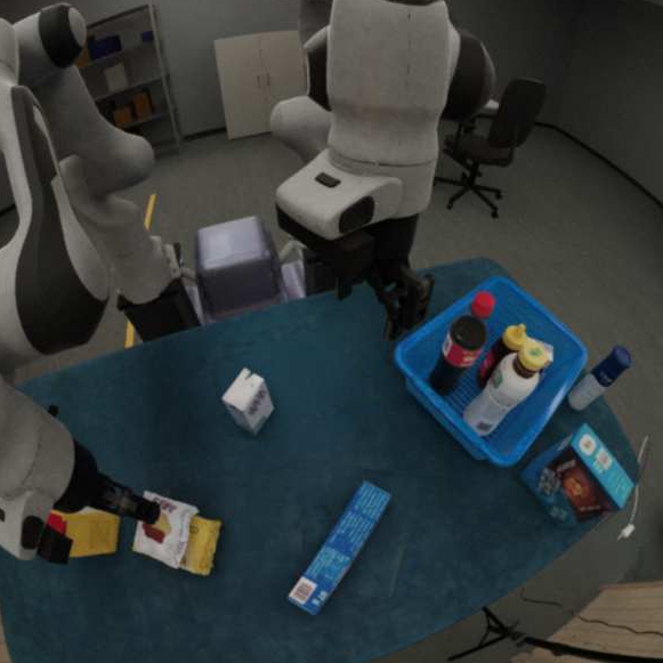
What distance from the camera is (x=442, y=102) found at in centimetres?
18.6

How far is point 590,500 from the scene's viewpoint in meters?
0.361

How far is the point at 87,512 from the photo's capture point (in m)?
0.371

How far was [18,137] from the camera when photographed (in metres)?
0.152

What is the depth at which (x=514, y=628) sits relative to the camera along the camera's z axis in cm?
67.7

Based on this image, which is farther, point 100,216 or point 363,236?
point 100,216

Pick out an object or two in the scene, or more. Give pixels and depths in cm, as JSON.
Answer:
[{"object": "white carton", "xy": [239, 401], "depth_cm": 48.6}, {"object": "yellow snack pack", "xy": [208, 538], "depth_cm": 40.9}, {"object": "spray can", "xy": [588, 391], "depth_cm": 52.7}, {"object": "white drink bottle", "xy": [488, 407], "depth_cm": 48.8}, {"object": "long blue box", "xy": [316, 595], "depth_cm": 36.7}, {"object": "cola bottle", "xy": [466, 340], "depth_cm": 46.7}]

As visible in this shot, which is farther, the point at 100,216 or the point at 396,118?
the point at 100,216

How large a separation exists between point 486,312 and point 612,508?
1.172ft

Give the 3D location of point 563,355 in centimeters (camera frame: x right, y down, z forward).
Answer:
(48.2, 4.6, 59.0)

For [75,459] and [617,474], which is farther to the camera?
[617,474]

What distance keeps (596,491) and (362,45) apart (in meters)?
0.577

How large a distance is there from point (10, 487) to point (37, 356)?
4.03 inches

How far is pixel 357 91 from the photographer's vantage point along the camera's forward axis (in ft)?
0.582

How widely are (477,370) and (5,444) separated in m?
0.691

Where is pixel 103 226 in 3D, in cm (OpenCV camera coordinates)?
(-47.3, -22.2, 57.1)

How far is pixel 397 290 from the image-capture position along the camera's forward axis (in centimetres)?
33.8

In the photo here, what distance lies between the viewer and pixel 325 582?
379 millimetres
